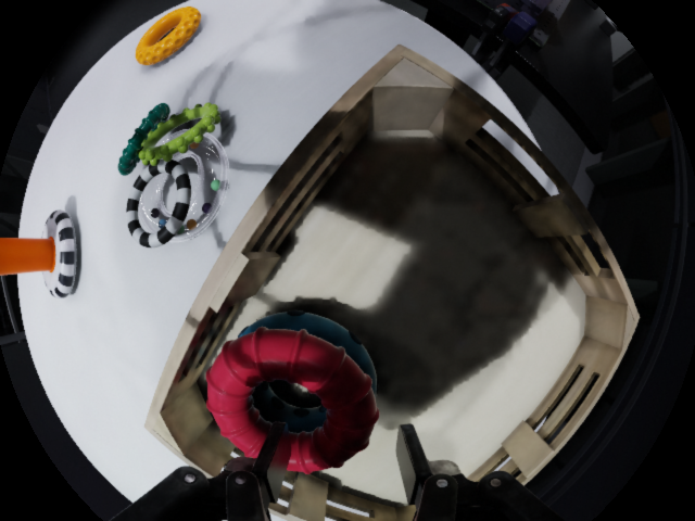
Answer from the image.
Looking at the red ring seen at (x=241, y=359) and the striped ring seen at (x=135, y=232), what sits nearer the lens is the red ring.
The camera is separated from the dark green ring seen at (x=141, y=135) by 107 millimetres.
In the comparison between the spot at (x=462, y=34) and the spot at (x=301, y=132), the closer to the camera is the spot at (x=301, y=132).
Ranking the light green ring seen at (x=198, y=130) and the spot at (x=146, y=408) by depth, the farther comes out as the spot at (x=146, y=408).
The camera is separated from the orange ring seen at (x=175, y=43) by 133 millimetres.
The distance from the camera to the spot at (x=536, y=203) is 120 millimetres.
